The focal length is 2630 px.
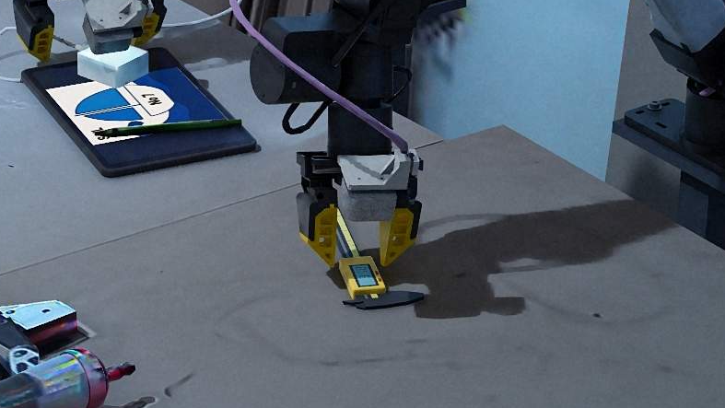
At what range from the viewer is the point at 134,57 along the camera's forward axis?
2.69 m

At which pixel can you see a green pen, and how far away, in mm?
(122,132), 2573 mm

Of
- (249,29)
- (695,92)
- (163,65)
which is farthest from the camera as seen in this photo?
(163,65)

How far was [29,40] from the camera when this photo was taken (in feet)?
8.84

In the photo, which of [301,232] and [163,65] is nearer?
[301,232]

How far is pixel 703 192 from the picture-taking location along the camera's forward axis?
2594 millimetres

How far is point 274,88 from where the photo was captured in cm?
224.7

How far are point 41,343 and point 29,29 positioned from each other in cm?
55.4

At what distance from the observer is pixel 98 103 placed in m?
2.64

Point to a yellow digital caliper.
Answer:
(365, 273)

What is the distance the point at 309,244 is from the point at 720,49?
47.0 centimetres

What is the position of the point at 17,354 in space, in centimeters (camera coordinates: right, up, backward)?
(-27.9, -12.1, -212.1)

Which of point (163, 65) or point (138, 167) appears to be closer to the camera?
point (138, 167)

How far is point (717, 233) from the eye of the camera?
261.9 cm

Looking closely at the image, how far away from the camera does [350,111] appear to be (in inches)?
90.11

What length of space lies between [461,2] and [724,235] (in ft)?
1.55

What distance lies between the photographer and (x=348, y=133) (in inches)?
90.23

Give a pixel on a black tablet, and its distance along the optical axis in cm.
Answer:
(181, 96), 266.2 cm

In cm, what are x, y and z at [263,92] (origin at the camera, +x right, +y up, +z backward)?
(-8.6, 9.6, -226.2)

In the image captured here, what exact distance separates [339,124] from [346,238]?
15.2 cm
